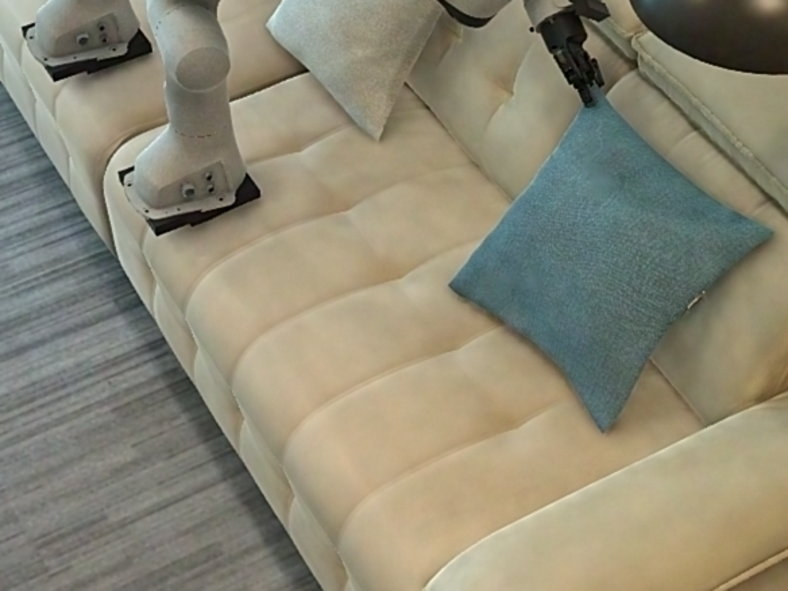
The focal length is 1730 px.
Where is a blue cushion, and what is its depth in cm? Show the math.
Location: (602, 197)
Edges: (530, 339), (675, 168)
Apparent size = √((675 − 530)² + (339 − 168)²) = 224 px
Actual size ≈ 37.7 cm
Depth = focal length × actual size ÷ apparent size = 1730 × 37.7 ÷ 224 = 291.2 cm
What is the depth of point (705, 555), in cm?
250.4
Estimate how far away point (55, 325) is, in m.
3.500
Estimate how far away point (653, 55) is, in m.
2.969
